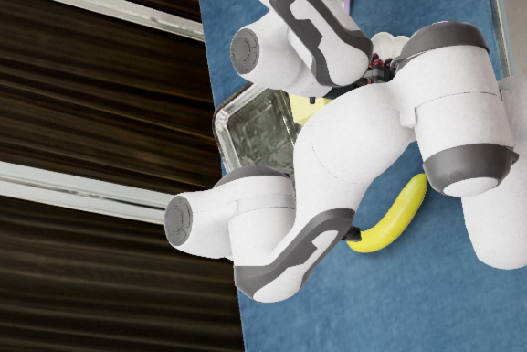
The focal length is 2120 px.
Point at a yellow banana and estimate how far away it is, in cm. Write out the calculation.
Location: (396, 220)
Endpoints: (358, 252), (426, 187)
Size in the image = sqrt((426 - 358)**2 + (252 - 187)**2) = 94 px
True size ~ 16.0 cm
Depth = focal length * true size / size in the image = 2120 * 16.0 / 94 = 360.9 cm
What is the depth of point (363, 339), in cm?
342.3
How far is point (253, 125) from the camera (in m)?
3.666
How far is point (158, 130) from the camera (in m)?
3.841
